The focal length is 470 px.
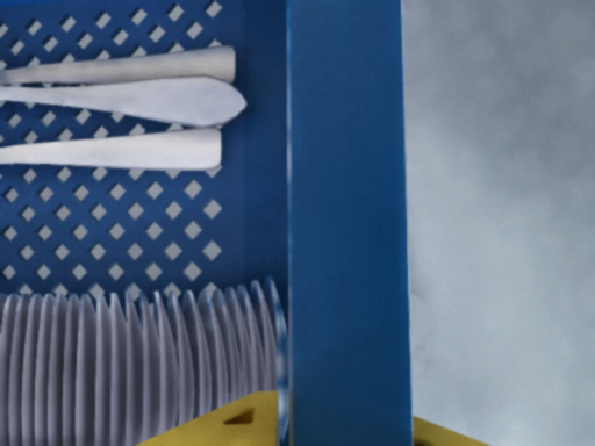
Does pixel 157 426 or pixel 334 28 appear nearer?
pixel 334 28

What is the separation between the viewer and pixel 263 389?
142mm

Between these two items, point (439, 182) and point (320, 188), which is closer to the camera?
point (320, 188)

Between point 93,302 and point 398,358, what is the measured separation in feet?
0.51

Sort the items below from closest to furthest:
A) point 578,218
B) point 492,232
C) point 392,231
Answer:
point 392,231 < point 578,218 < point 492,232

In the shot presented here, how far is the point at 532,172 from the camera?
15.1 centimetres

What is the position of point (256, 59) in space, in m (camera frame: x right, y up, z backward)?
(-0.016, 0.063, -0.182)

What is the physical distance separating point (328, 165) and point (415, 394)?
0.16m

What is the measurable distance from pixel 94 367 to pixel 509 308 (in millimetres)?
142

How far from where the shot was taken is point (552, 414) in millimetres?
151

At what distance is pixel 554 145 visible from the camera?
0.14m

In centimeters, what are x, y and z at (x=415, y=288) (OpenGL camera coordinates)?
(4.9, -2.7, -19.5)

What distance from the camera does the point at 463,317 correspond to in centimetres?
18.2

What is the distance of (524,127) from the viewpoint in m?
0.15

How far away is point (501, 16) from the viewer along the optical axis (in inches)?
5.62

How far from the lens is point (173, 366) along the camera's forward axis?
0.15m

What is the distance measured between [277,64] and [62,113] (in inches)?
3.62

